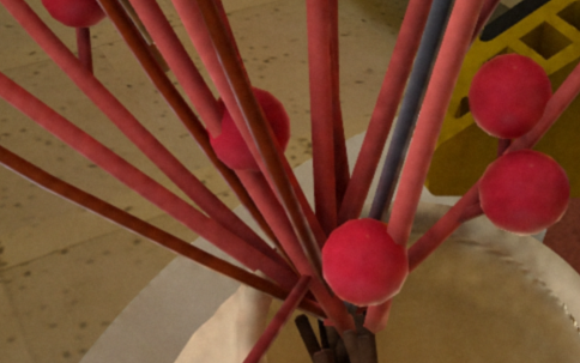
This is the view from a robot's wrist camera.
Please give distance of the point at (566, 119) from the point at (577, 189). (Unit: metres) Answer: Approx. 0.027 metres
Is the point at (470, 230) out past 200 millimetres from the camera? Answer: Nope
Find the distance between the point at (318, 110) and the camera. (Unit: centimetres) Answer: Approx. 13.2 centimetres
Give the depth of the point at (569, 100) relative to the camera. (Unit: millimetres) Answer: Approx. 130 millimetres
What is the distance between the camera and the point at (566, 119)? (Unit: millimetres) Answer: Approx. 196 millimetres
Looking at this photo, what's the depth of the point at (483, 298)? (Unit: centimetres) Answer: Approx. 18.8 centimetres
